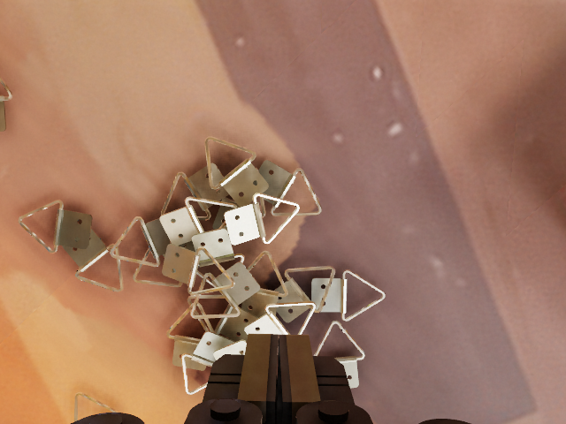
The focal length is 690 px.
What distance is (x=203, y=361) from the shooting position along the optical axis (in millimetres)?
284

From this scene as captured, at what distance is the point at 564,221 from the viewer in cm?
28.2

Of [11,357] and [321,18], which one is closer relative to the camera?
[321,18]

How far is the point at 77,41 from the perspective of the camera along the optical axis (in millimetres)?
268

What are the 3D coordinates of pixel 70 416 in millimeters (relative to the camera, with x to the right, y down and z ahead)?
(-92, 89, 298)

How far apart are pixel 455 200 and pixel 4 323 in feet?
0.638

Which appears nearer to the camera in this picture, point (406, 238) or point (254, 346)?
point (254, 346)

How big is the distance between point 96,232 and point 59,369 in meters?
0.063

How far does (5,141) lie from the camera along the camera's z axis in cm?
27.6

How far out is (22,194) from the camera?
11.02 inches

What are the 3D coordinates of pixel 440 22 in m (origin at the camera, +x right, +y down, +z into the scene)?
(0.060, -0.073, 0.267)

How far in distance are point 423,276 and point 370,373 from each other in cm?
4.7

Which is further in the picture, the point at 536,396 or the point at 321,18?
the point at 536,396

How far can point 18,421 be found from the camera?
0.980ft

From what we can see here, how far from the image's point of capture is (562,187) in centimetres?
27.9

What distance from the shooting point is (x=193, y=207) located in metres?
0.281

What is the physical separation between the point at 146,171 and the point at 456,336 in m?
0.145
